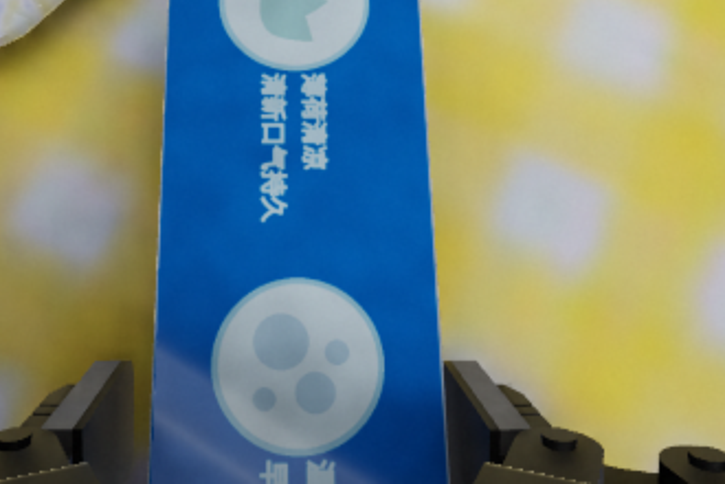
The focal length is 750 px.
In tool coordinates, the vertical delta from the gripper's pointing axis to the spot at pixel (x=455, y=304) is 1.4 centimetres up.
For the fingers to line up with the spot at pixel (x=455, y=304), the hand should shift 4.1 centimetres to the right.
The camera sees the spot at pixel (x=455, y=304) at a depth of 18.2 centimetres.
